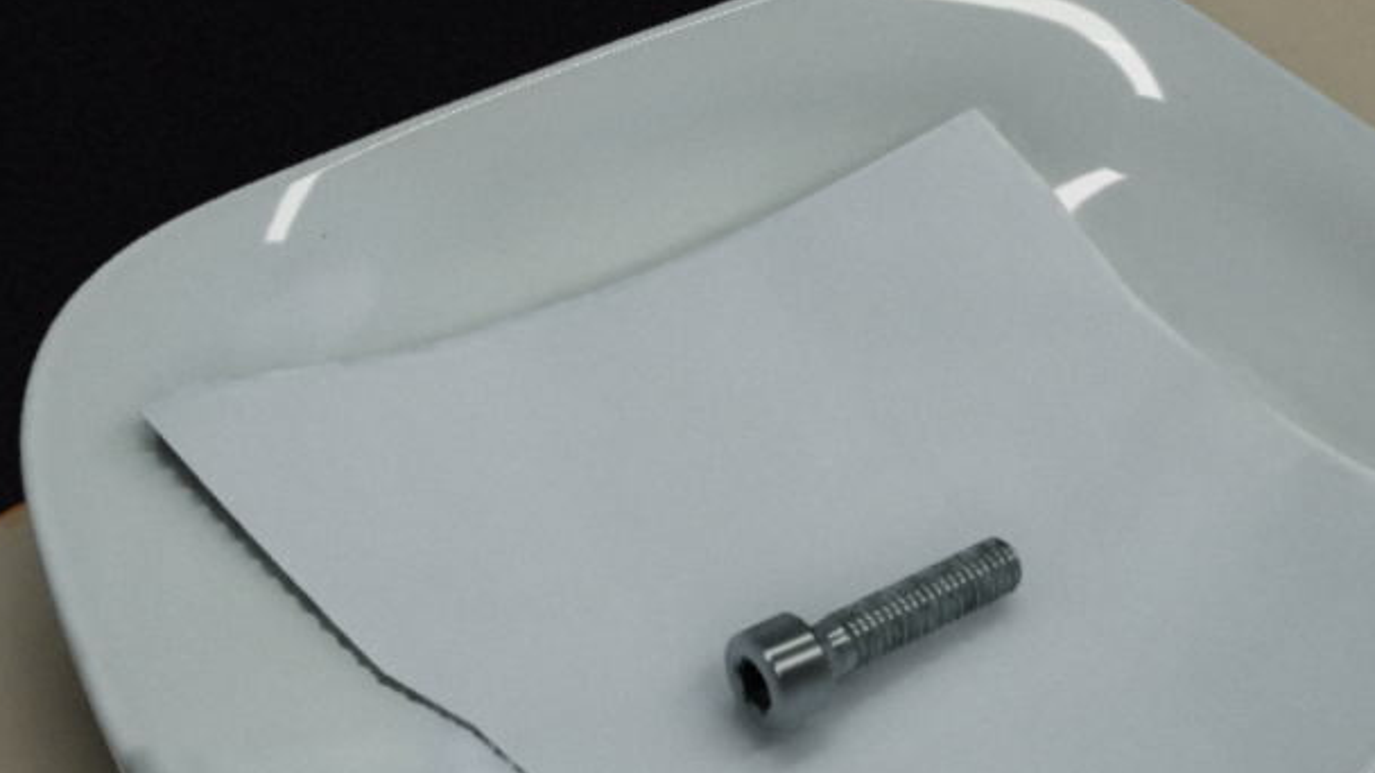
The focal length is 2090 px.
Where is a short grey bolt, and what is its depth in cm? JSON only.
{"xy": [779, 672], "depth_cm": 18.9}
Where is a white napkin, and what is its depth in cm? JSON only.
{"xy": [539, 471], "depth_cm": 21.2}
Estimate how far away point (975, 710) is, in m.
0.200
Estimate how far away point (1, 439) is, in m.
1.196
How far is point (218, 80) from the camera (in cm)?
143.5
